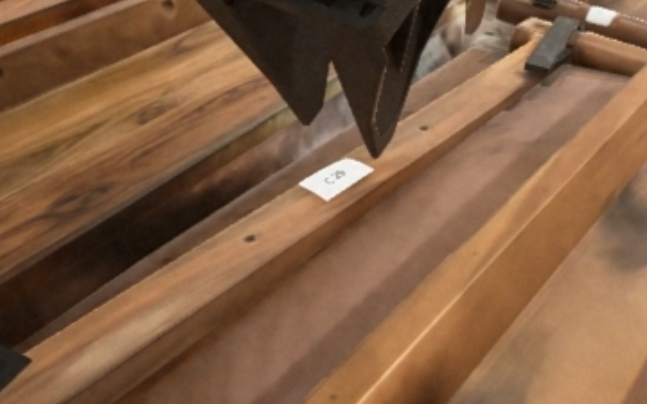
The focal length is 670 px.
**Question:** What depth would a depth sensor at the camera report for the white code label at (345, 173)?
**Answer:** 0.396 m.

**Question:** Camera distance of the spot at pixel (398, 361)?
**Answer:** 0.243 m.

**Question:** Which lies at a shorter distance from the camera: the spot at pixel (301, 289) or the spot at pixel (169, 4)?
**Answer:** The spot at pixel (301, 289).

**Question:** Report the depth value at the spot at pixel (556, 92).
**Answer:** 0.511 m.

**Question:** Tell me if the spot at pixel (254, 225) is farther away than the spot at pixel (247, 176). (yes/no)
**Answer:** No.

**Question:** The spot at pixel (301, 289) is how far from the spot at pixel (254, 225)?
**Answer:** 0.046 m.

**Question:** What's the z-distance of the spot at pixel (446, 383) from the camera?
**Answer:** 0.269 m.

